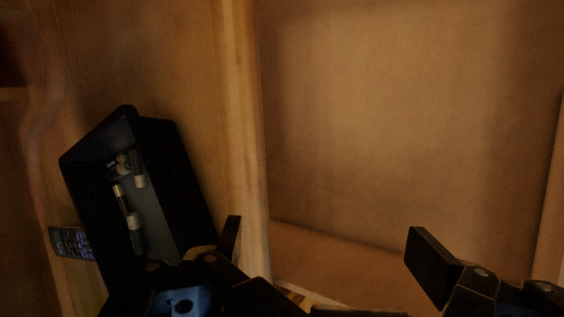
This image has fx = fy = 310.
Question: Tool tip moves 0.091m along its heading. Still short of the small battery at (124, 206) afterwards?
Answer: Yes.

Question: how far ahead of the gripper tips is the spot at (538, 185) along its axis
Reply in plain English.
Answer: 0.102m forward.

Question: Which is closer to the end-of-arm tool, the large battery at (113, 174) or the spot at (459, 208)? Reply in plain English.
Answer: Pretty sure it's the spot at (459, 208).

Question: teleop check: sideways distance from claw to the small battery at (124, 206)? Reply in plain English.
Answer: Around 0.200m left.

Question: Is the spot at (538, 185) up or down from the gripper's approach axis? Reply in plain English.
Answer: Move the gripper down.

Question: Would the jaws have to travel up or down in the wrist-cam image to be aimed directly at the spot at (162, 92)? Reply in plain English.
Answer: It's up.

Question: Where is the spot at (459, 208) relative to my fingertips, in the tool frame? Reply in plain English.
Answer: The gripper should go 0.166m right, 0.048m down and 0.137m forward.

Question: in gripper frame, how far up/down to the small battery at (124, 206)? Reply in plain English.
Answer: The gripper should go 0.062m down.

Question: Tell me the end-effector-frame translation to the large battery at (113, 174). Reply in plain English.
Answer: It's 0.204m left, 0.021m down and 0.179m forward.

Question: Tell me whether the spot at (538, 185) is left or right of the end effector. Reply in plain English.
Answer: Right, that's it.

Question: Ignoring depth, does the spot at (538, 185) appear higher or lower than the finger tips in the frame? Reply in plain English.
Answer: The spot at (538, 185) is higher in the frame.

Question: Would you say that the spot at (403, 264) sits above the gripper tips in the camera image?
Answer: No.

